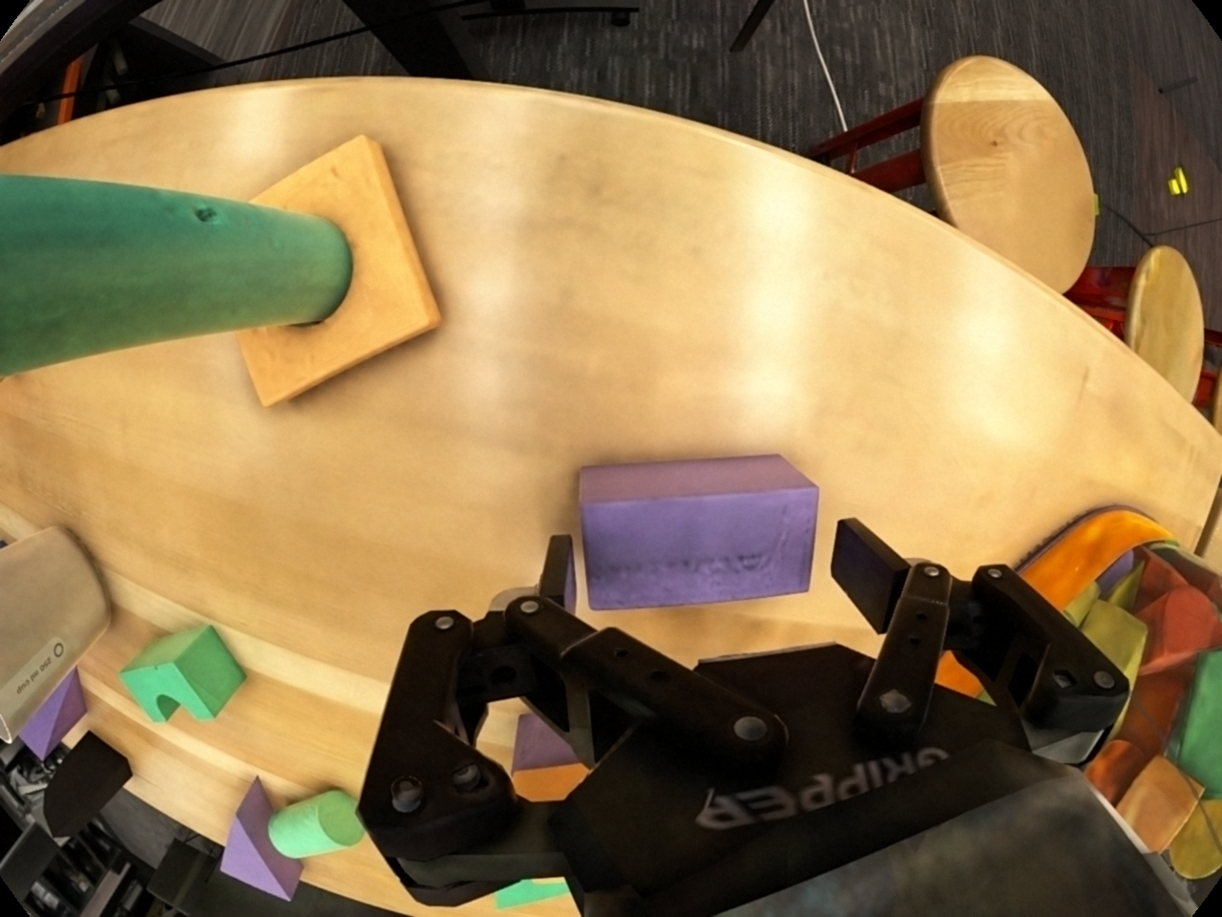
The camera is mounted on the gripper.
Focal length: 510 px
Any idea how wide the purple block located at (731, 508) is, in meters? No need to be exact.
0.05 m or so.

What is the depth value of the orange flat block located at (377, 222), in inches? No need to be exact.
6 in from the camera.

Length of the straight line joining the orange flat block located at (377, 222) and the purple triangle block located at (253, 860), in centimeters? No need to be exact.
Just about 43 cm.

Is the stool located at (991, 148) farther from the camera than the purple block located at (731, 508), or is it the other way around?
The stool is farther.

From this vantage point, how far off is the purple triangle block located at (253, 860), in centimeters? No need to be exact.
Close to 23 cm.

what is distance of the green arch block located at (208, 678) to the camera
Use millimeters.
The green arch block located at (208, 678) sits about 189 mm away.

